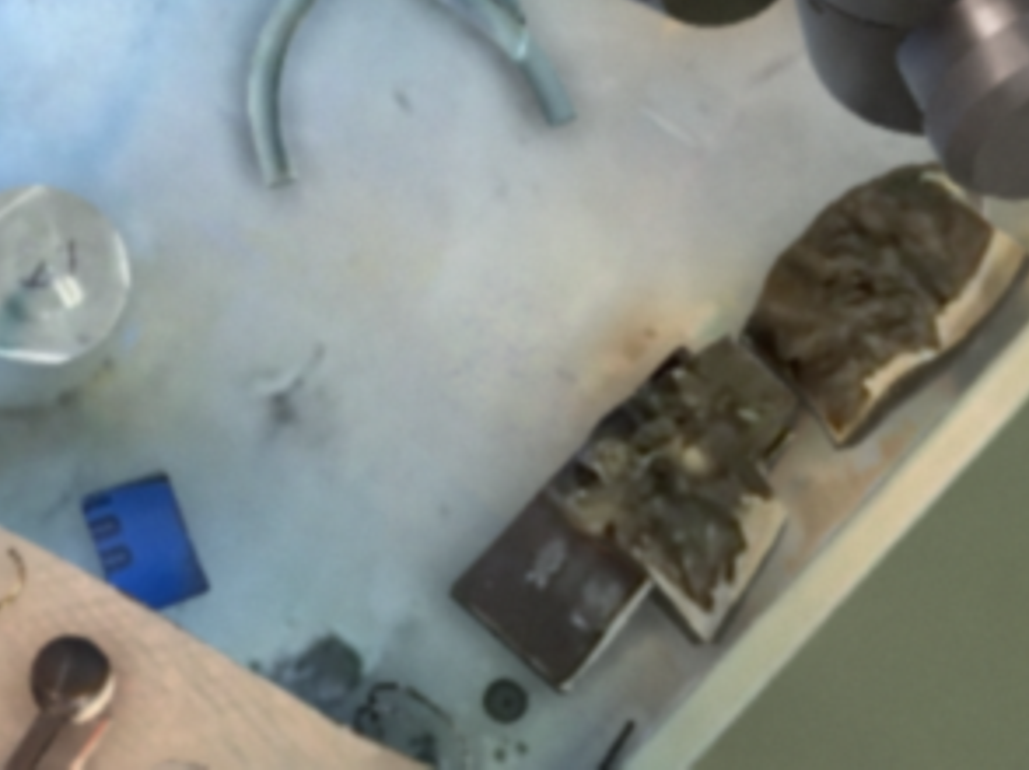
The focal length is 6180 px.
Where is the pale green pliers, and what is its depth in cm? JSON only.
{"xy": [281, 33], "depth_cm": 168.6}
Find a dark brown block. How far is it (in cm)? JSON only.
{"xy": [659, 488], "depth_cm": 163.2}
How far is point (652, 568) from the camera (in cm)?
163.5
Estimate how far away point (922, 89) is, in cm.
133.5
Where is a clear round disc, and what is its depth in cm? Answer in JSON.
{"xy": [54, 278], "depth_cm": 165.8}
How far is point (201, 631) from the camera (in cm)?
164.1
